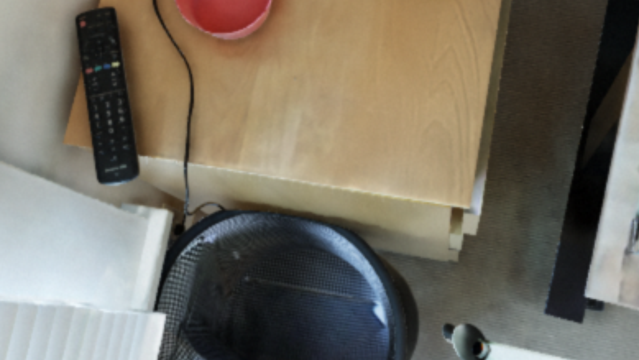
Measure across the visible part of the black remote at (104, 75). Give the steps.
Real span ≈ 21.6 cm
Opposite edges: (95, 8), (119, 184)
Span in pixels = √((119 − 95)² + (184 − 8)²) = 178 px
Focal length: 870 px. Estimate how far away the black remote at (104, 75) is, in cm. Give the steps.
Distance = focal length × real span ÷ span in pixels = 870 × 21.6 ÷ 178 = 105.6 cm
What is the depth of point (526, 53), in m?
1.776
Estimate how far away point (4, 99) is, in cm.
93.2
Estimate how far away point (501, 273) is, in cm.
167.6
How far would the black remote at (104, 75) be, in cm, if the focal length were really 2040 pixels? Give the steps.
Distance = focal length × real span ÷ span in pixels = 2040 × 21.6 ÷ 178 = 247.6 cm
